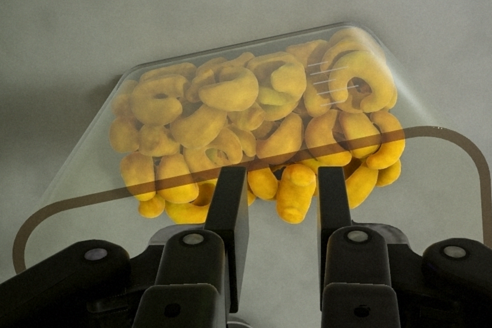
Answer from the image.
Please estimate the real-world length of the puff at (294, 188), taking its longest visible dimension. (Unit: centimeters) Tell me briefly.
My estimate is 3.1 centimetres.
4 centimetres of clearance, enough for the puff at (294, 188)? Yes or no?
Yes.
